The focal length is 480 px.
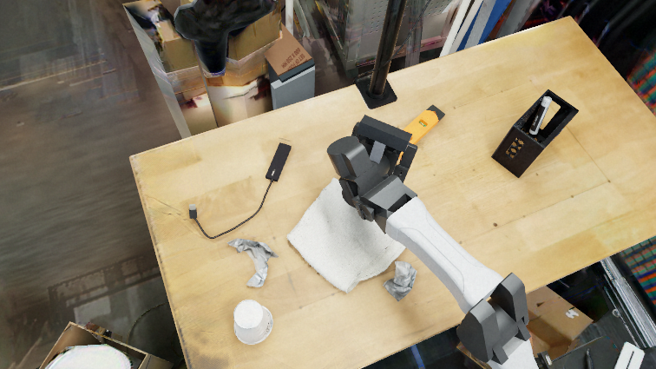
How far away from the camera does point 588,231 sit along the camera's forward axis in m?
1.040

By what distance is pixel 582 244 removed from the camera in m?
1.026

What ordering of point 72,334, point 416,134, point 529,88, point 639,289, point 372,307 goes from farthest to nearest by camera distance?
point 639,289 → point 72,334 → point 529,88 → point 416,134 → point 372,307

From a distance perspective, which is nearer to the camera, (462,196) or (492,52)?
(462,196)

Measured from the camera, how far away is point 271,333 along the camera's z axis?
36.23 inches

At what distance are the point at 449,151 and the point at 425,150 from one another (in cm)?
5.4

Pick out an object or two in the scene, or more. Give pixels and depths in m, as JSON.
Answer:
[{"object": "black usb hub", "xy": [284, 150], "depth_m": 1.085}, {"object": "black pen holder", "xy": [532, 148], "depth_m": 0.994}, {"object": "crumpled foil", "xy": [404, 269], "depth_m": 0.968}, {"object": "orange spirit level", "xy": [419, 127], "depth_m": 1.120}, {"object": "white paper cup", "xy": [256, 327], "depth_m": 0.840}, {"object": "usb hub cable", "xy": [192, 214], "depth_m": 0.992}]

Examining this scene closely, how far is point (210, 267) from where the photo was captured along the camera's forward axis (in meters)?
0.972

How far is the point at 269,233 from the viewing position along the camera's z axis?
1.009m

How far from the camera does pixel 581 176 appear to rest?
1.099 m

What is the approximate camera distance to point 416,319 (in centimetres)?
94.3

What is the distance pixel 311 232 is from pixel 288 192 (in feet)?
0.373

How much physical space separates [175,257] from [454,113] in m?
0.712

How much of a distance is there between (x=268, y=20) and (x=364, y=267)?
82.7cm

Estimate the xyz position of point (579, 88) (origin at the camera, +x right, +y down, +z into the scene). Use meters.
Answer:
(0.627, -0.238, 1.209)

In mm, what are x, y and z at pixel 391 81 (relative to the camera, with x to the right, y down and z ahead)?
(157, -255, 1197)

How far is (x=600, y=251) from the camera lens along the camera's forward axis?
1021 millimetres

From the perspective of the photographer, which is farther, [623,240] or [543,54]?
[543,54]
